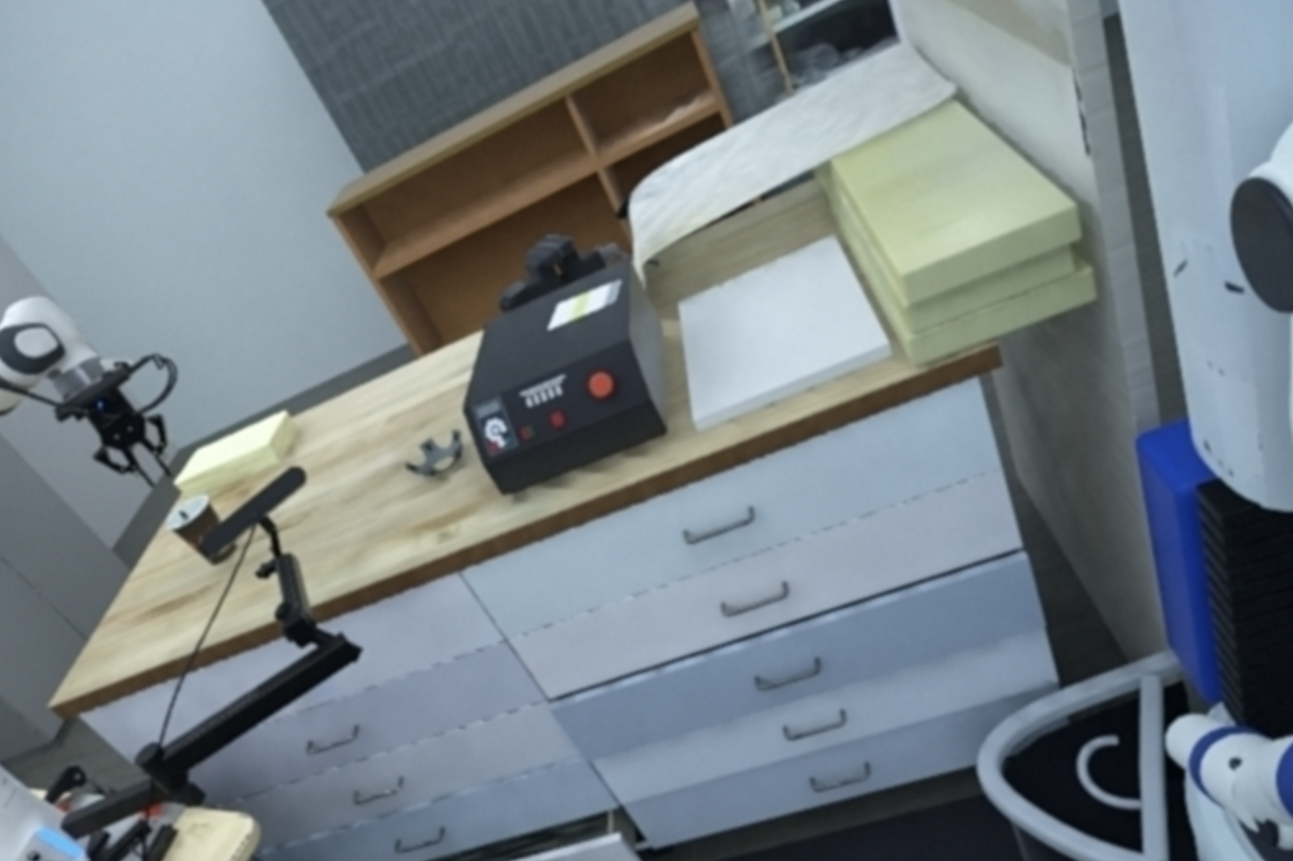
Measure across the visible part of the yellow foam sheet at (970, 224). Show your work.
True size ≈ 28.4 cm
Edge pixels: (865, 277), (1051, 184)
Apparent size = √((1051 - 865)² + (277 - 184)²) = 208 px
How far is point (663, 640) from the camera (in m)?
1.53
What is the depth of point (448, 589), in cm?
148.5
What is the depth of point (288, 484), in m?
1.36
